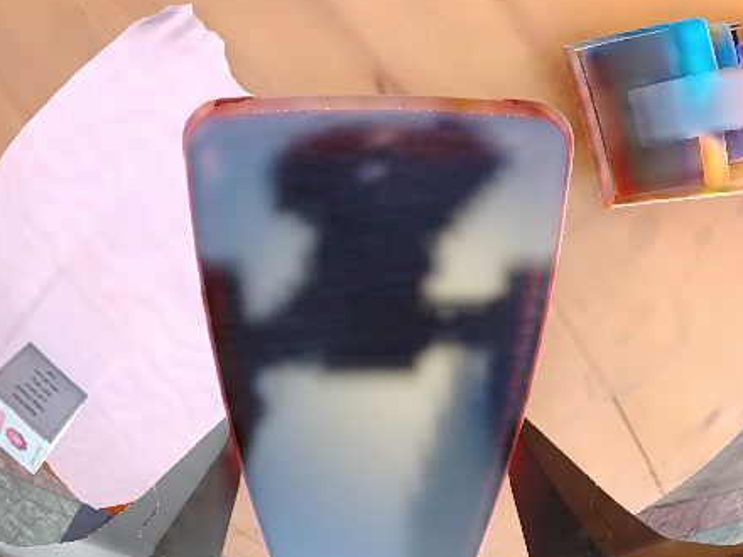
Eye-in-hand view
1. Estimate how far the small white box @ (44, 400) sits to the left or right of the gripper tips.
16.3 cm left.
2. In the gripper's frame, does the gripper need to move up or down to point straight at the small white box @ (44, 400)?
Down.
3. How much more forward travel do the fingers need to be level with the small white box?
3.7 cm.
